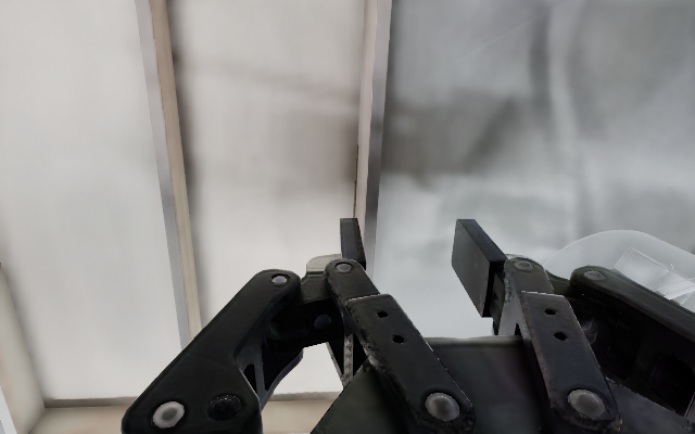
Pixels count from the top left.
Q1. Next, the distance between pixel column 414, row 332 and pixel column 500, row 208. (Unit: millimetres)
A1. The distance is about 155 mm.

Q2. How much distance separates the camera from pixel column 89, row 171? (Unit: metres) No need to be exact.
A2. Looks like 0.20 m.

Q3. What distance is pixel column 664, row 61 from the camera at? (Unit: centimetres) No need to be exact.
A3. About 20 cm.

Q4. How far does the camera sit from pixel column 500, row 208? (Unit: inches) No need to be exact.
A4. Looks like 9 in.

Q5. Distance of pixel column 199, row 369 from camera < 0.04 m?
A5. no

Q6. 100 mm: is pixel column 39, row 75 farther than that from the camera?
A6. yes

